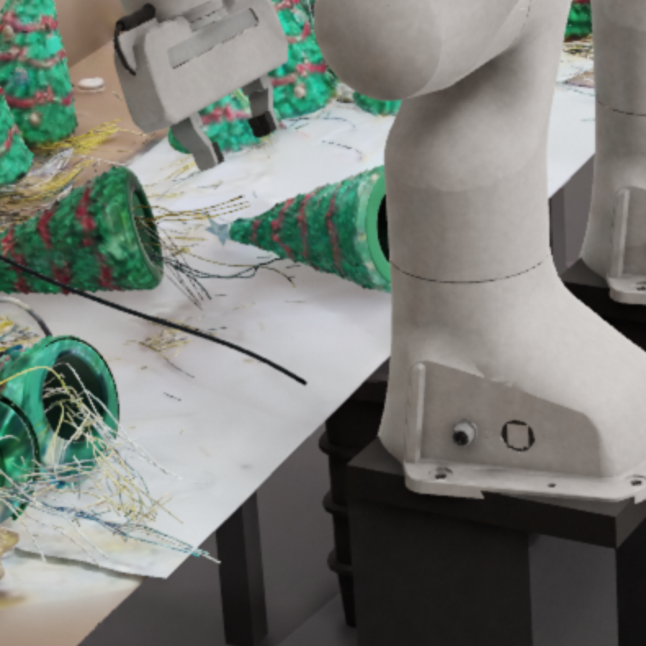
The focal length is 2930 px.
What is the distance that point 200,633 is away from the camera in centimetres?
335.0

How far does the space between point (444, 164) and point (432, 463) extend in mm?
213

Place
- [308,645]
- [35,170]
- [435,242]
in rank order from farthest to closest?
[308,645]
[35,170]
[435,242]

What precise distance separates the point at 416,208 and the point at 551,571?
28.0 cm

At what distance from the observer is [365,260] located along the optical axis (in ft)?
7.528

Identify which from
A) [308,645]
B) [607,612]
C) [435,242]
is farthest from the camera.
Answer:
[308,645]

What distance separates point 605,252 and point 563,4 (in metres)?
0.369

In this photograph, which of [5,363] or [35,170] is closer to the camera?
[5,363]

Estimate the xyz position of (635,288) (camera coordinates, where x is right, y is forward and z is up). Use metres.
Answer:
(0.241, 2.256, 0.026)

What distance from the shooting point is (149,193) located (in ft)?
8.415

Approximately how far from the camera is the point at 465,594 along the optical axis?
6.662 ft

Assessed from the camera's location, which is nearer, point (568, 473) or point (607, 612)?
point (568, 473)

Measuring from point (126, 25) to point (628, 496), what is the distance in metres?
0.593

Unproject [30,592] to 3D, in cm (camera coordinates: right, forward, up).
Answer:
(-19.3, 193.7, -17.8)

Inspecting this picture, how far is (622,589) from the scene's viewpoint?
238.9cm

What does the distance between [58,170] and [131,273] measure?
325 mm

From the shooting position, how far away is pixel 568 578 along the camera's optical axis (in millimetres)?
2057

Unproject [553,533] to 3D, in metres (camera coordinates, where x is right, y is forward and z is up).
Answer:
(0.154, 1.954, -0.141)

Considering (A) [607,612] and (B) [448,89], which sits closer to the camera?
(B) [448,89]

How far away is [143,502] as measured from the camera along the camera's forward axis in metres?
1.979

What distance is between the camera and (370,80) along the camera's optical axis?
1.841 m

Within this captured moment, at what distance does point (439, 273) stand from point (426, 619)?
0.261m

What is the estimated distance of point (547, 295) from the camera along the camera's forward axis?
1983 mm
